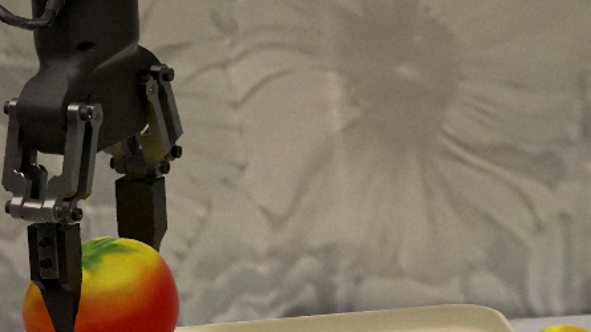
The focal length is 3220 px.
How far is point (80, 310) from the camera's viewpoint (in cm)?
148.3

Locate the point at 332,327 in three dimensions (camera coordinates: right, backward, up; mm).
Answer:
(21, -1790, -90)

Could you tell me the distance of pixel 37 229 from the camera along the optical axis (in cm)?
146.6

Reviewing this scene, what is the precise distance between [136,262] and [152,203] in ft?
0.146

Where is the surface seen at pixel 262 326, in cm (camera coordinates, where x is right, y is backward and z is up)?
(-1.8, -178.5, -8.9)

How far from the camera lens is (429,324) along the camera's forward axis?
70.76 inches

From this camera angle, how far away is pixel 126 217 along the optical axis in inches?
60.68

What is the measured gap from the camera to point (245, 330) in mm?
1783

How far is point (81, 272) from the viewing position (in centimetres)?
147.7

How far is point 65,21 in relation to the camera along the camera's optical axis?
1.459 m

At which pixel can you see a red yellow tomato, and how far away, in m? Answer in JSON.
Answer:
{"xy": [121, 280], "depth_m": 1.488}

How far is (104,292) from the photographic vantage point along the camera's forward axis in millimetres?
1485
